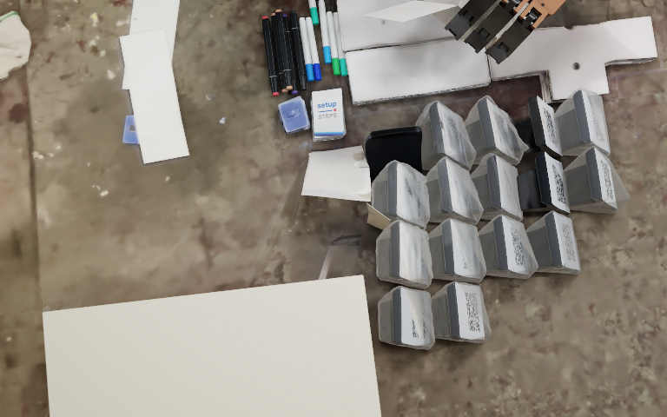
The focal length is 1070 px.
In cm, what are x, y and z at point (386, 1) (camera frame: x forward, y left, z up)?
(200.6, -10.0, 39.0)

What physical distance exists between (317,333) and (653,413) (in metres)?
0.656

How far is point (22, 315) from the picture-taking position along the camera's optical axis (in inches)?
76.29

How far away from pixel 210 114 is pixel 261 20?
0.207 meters

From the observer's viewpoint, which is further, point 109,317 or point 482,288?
point 482,288

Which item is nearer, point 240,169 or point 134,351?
point 134,351

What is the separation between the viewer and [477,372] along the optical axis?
6.288 ft

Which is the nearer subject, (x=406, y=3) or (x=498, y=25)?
(x=498, y=25)

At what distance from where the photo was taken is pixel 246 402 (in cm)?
166.9

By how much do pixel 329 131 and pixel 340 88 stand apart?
87 mm

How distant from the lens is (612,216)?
196.6cm

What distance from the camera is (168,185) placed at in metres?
1.980

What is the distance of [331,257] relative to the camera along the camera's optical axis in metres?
1.954

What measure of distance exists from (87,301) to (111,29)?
0.520 meters

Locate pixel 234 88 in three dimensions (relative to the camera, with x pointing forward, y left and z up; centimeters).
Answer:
(201.2, 18.8, 22.7)

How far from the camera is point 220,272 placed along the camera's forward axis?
76.78 inches

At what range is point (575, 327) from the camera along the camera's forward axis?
1930mm
